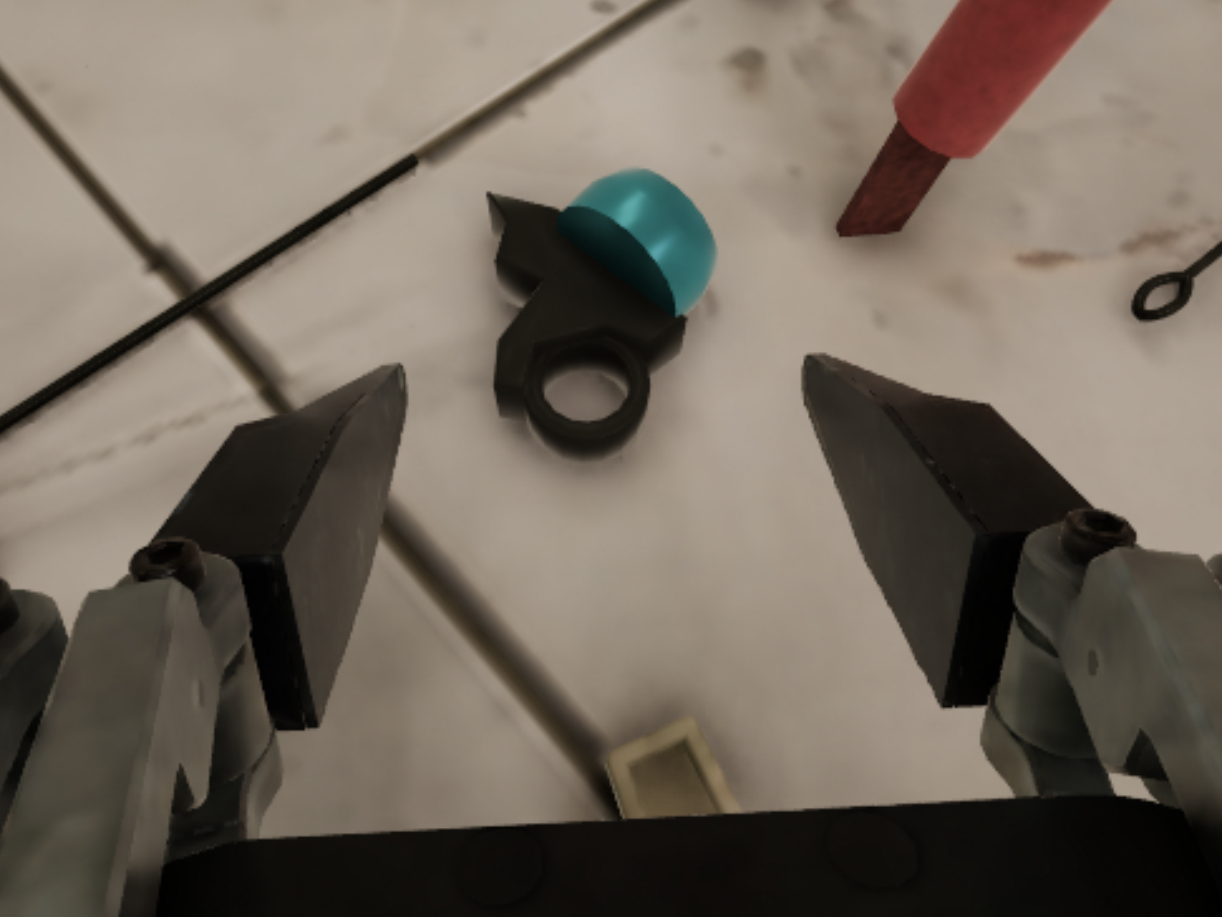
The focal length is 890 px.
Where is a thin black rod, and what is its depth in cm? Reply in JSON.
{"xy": [296, 233], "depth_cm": 20.0}
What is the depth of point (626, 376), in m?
0.18
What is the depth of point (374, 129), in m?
0.22
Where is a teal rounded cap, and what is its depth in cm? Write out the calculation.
Position in the image: (616, 273)
Edges: (600, 179), (611, 458)
Span in the image = sqrt((611 - 600)^2 + (458 - 179)^2) = 279 px
Real span: about 5.4 cm
Depth = focal length * real span / span in the image = 890 * 5.4 / 279 = 17.2 cm
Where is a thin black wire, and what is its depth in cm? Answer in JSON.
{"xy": [1190, 270], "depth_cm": 19.7}
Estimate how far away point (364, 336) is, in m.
0.19
